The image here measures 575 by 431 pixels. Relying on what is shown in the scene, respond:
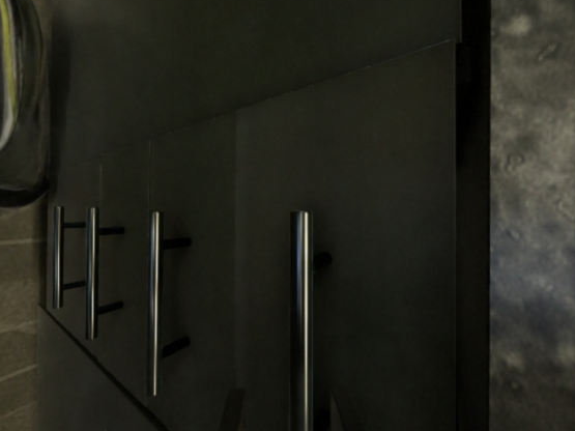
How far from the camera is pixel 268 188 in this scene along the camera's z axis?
17.1 cm

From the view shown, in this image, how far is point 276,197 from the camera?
168 mm

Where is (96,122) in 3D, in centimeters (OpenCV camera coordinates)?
(-29.6, -14.4, 34.9)

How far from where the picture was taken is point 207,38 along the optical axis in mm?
207

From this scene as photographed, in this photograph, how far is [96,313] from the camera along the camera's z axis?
0.894 feet

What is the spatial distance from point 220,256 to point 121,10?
364 mm

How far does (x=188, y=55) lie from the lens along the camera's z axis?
223 millimetres

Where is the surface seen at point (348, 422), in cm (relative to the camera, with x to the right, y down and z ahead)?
(2.0, 7.0, 8.5)

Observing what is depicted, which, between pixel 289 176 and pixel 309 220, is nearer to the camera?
pixel 309 220

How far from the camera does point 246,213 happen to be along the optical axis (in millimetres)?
183

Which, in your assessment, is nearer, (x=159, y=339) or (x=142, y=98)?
(x=159, y=339)

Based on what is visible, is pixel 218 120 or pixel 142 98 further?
pixel 142 98

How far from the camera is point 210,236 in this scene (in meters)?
0.206

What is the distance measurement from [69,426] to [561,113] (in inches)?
27.93

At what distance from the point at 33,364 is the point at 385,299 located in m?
0.858

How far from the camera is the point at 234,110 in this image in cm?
19.0

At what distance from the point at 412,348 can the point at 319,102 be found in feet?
0.473

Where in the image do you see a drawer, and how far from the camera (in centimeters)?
[206, 338], 21.0 centimeters
